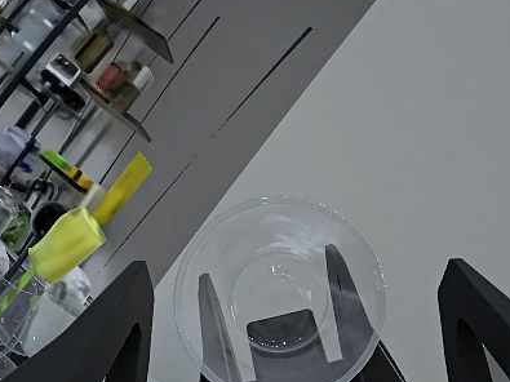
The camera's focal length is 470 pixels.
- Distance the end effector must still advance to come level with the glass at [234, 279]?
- 0.033 m
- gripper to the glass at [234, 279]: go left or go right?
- Left
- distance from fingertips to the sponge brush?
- 0.379 m
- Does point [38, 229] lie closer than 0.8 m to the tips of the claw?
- Yep
